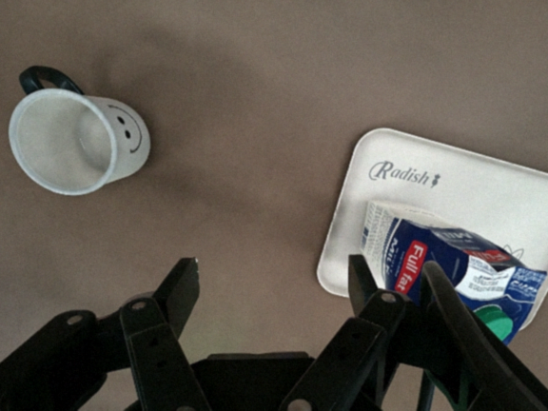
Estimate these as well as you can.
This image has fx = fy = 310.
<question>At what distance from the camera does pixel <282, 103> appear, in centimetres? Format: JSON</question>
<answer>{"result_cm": 36.3}</answer>
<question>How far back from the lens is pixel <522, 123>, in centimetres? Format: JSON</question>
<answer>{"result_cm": 35.1}</answer>
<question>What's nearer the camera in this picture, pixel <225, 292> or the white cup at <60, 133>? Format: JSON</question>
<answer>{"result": "white cup at <60, 133>"}</answer>
